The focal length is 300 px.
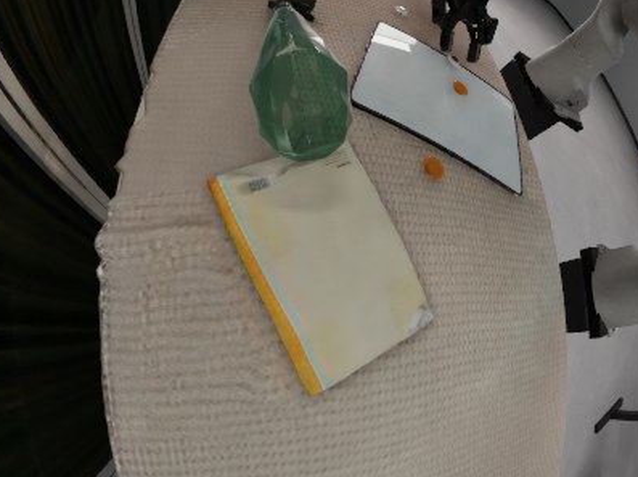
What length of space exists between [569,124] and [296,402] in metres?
0.83

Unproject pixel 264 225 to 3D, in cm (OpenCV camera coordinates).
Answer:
(-4.9, -1.2, 26.7)

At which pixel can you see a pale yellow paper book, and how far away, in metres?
(290, 233), 0.271 metres

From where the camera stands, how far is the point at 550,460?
0.29 m

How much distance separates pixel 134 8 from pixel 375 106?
0.83 meters

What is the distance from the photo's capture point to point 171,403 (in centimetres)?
21.0

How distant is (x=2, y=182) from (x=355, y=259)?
44.0 cm

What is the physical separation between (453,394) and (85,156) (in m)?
0.73

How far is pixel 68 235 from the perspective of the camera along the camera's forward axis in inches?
16.13

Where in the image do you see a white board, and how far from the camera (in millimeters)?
(428, 95), 383 millimeters

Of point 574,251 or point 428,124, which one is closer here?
point 428,124

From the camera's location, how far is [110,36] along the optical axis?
0.51 m

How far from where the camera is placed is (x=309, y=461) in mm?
224

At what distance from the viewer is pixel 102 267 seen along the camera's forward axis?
0.734ft

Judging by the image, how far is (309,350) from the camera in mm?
248

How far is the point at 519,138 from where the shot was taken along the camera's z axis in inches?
17.19

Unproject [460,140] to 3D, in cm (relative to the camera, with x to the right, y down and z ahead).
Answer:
(19.4, -13.8, 37.4)

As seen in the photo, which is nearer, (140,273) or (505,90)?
(140,273)

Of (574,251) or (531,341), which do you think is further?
(574,251)
